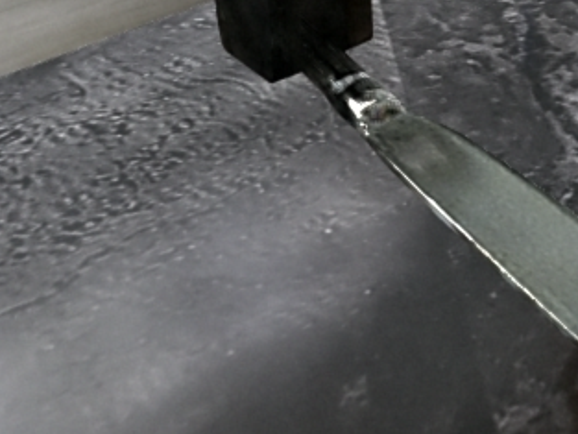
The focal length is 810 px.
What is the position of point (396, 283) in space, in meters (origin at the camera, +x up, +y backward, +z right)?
(-0.017, -0.218, 0.028)

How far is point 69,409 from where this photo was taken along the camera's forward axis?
193 millimetres

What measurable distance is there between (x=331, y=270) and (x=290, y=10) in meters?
0.086

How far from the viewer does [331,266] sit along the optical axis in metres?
0.220

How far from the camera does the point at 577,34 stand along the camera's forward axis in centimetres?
28.7

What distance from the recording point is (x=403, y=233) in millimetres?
228

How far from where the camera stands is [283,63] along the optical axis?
159 mm

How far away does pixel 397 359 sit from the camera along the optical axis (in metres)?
0.205

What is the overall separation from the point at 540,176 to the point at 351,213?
60 millimetres

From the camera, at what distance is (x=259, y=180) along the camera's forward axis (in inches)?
9.33

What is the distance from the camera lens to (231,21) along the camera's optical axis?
0.165 m

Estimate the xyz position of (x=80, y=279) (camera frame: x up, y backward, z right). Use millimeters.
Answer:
(-16, -214, -54)

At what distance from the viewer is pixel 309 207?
0.232 meters

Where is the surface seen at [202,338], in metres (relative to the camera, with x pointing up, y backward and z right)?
(-0.029, -0.206, -0.021)
